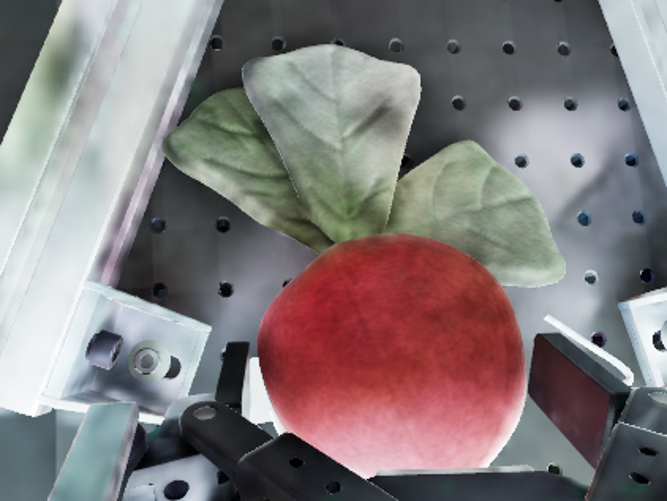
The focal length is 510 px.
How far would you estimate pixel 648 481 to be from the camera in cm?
8.5

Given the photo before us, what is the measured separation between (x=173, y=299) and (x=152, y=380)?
0.031m

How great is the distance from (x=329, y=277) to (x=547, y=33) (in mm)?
172

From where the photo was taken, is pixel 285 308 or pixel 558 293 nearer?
pixel 285 308

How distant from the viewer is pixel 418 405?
125mm

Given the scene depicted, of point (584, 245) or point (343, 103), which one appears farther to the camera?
point (584, 245)

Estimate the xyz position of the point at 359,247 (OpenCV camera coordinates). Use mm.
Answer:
(7, 0, 146)

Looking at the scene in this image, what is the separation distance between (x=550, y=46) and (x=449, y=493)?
0.214 metres

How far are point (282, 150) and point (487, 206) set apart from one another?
79mm

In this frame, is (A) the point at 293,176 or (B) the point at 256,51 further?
(B) the point at 256,51

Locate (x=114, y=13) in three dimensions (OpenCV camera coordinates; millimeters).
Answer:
(-75, -80, 174)

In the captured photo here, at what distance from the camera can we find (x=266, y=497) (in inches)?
3.32

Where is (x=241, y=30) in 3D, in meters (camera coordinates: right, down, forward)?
(-0.039, -0.090, 0.215)

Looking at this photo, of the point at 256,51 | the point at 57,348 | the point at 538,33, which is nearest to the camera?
the point at 57,348

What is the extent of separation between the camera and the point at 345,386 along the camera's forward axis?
128 mm

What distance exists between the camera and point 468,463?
0.131m

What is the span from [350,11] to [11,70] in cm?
14.3

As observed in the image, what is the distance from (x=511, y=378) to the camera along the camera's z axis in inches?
5.19

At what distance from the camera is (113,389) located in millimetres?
172

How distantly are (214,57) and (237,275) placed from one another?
9.0 cm

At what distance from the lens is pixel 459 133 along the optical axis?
0.226 meters

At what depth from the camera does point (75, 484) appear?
0.080 metres

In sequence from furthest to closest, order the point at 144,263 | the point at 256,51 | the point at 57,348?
the point at 256,51 > the point at 144,263 > the point at 57,348
